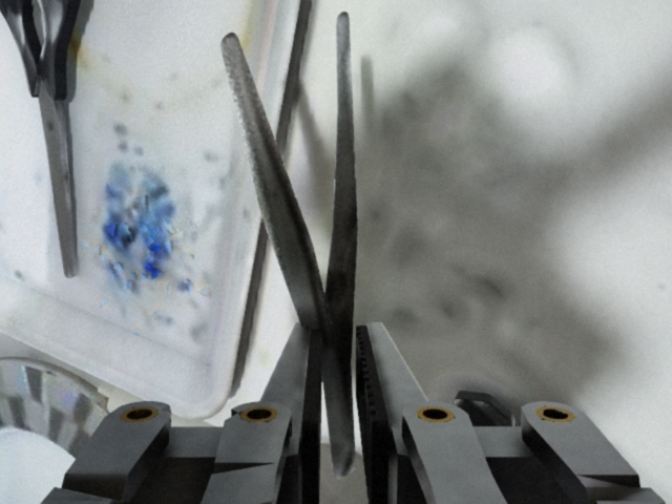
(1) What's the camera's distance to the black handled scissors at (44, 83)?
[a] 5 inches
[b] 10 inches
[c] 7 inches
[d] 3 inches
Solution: [b]
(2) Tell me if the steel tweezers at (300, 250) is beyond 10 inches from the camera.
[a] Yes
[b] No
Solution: [b]
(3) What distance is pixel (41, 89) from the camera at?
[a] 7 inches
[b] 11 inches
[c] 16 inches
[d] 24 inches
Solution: [b]
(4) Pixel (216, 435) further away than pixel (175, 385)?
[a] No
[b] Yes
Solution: [a]
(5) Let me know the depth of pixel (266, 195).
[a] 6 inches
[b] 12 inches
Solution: [a]
